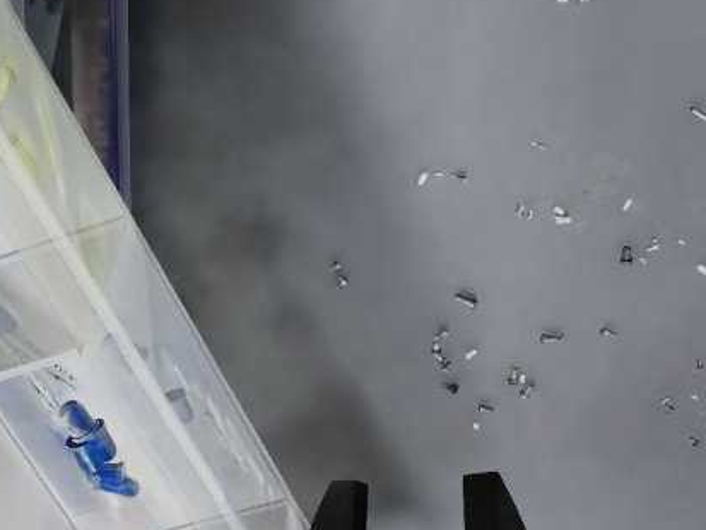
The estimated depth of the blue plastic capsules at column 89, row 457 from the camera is 0.242 meters.
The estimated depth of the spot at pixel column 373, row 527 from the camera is 0.354 meters.
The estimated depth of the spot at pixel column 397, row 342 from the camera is 0.325 meters.
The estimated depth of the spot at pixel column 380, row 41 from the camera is 0.281 meters.
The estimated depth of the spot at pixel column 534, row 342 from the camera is 0.323 meters.
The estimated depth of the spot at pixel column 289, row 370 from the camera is 0.330 meters.
